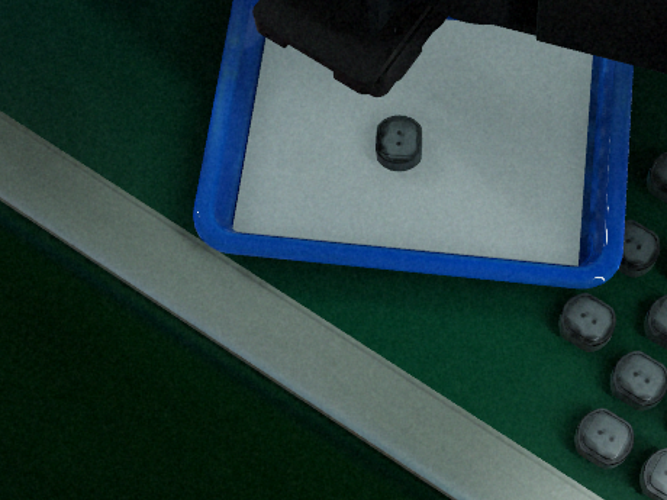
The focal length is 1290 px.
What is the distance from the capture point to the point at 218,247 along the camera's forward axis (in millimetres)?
658

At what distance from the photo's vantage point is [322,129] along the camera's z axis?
0.696 meters

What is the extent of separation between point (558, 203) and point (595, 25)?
20.7cm

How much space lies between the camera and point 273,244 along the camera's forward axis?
655mm

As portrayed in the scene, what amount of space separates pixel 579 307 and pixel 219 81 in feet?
0.733

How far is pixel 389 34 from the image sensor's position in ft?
1.869

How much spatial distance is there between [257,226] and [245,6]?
122 millimetres

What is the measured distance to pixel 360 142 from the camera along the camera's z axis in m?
0.692

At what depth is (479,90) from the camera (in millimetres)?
696

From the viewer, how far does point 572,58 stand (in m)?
0.697

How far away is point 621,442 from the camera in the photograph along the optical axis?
62.0cm

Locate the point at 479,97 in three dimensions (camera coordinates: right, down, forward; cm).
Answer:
(7.9, -8.3, 69.4)

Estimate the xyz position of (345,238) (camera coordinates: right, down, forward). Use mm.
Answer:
(7, -6, 675)

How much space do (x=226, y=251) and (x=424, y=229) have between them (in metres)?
0.103
